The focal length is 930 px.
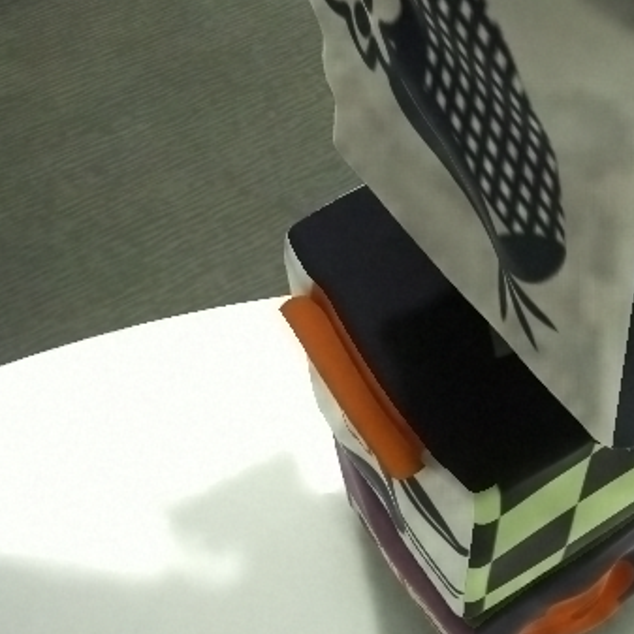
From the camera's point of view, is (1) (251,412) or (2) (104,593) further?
(1) (251,412)

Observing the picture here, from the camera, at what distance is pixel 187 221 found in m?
1.380

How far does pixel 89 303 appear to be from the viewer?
1317mm

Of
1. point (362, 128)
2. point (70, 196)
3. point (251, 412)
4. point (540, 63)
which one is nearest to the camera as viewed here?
point (540, 63)

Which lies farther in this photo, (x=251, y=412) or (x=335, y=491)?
(x=251, y=412)

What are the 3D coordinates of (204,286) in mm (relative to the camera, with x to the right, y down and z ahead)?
(-157, -43, 1310)

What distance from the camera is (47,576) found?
334 millimetres

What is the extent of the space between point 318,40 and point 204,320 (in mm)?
1282

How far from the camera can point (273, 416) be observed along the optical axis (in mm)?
356

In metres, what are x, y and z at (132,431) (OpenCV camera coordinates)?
(-0.070, 0.043, 0.360)

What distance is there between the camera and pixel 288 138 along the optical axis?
1451mm

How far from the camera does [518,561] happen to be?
210 mm

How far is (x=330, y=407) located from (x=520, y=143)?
0.464ft

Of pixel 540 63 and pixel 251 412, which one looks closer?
pixel 540 63

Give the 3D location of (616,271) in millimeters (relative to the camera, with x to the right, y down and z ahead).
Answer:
(33, -5, 102)

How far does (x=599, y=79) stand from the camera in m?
0.084

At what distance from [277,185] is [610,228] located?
131.9cm

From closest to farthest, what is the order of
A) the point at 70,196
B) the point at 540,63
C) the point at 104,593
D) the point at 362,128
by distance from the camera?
the point at 540,63
the point at 362,128
the point at 104,593
the point at 70,196

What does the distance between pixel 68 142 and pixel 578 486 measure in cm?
142.1

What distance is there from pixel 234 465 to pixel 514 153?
0.255 meters

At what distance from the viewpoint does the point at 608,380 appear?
0.119 m

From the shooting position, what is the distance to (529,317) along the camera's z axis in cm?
13.3

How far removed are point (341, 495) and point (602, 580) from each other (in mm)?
107
